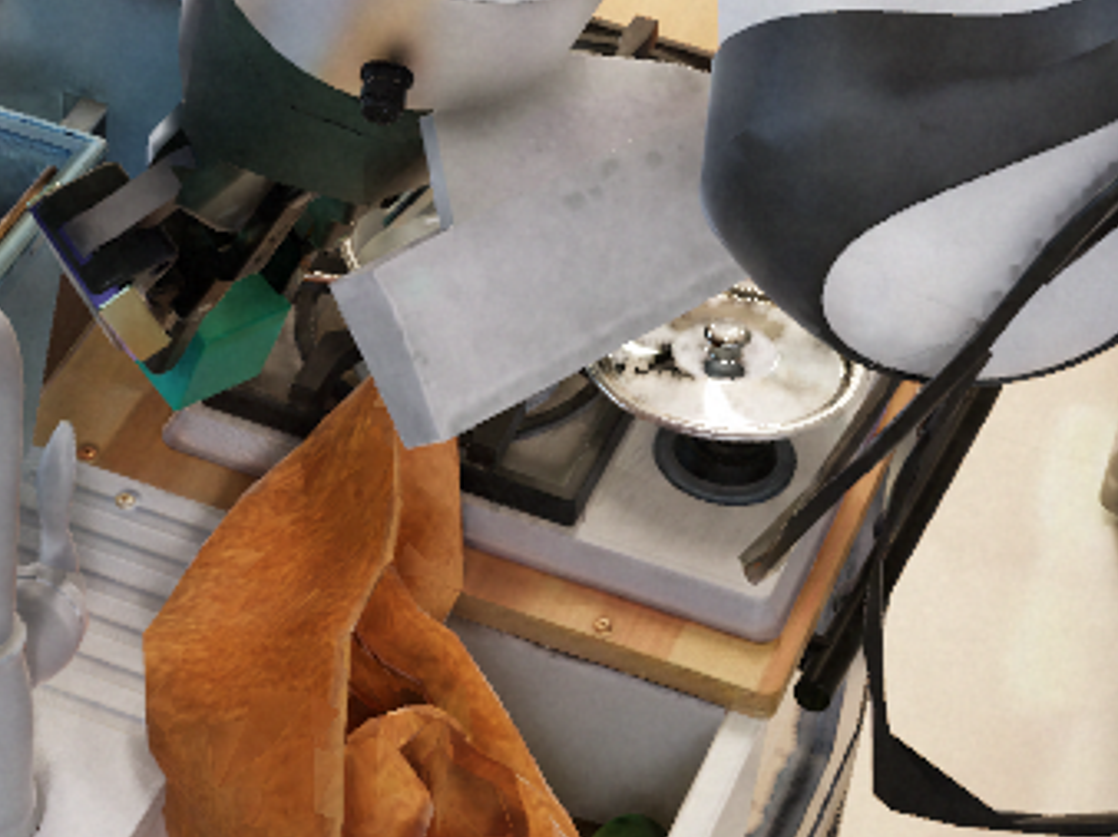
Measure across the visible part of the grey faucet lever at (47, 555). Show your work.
Actual size ≈ 6.8 cm
Edge pixels: (40, 456), (57, 674)
Size in the image = √((57 − 40)² + (674 − 456)²) = 219 px
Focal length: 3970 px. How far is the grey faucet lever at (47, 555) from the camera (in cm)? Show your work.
Distance from the camera = focal length × actual size ÷ size in the image = 3970 × 6.8 ÷ 219 = 123.3 cm
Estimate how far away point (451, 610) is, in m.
1.342
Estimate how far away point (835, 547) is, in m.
1.372
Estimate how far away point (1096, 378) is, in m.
2.378
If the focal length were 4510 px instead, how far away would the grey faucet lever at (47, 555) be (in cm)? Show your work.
Distance from the camera = focal length × actual size ÷ size in the image = 4510 × 6.8 ÷ 219 = 140.0 cm
